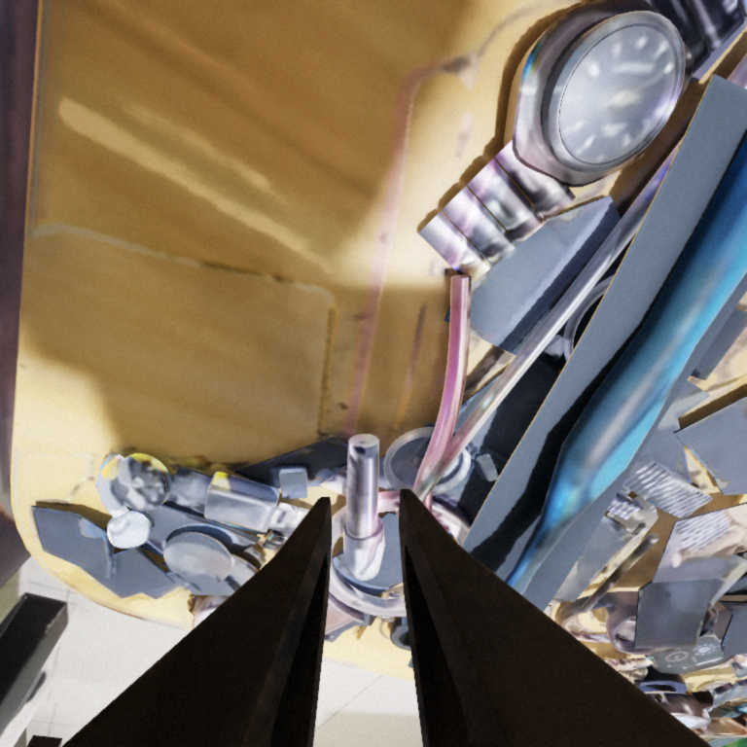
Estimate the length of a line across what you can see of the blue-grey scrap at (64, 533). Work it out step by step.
Actual span ≈ 3.1 cm
Edges: (35, 521), (112, 554)
Apparent span = sqrt((112 - 35)^2 + (554 - 521)^2) = 84 px
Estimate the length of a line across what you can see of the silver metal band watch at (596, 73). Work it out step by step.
Actual span ≈ 3.0 cm
Edges: (542, 33), (666, 124)
Apparent span = sqrt((666 - 542)^2 + (124 - 33)^2) = 154 px
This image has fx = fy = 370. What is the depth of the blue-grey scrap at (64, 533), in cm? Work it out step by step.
Depth = focal length * actual span / apparent span = 370 * 3.1 / 84 = 13.7 cm
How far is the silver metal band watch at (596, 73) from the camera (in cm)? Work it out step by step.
Depth = focal length * actual span / apparent span = 370 * 3.0 / 154 = 7.2 cm
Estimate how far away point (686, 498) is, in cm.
13.7
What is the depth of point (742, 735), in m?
0.230
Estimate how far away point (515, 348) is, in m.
0.108
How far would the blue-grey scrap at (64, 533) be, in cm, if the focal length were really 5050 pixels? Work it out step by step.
Depth = focal length * actual span / apparent span = 5050 * 3.1 / 84 = 186.4 cm
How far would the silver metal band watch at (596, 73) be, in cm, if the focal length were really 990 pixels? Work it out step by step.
Depth = focal length * actual span / apparent span = 990 * 3.0 / 154 = 19.3 cm
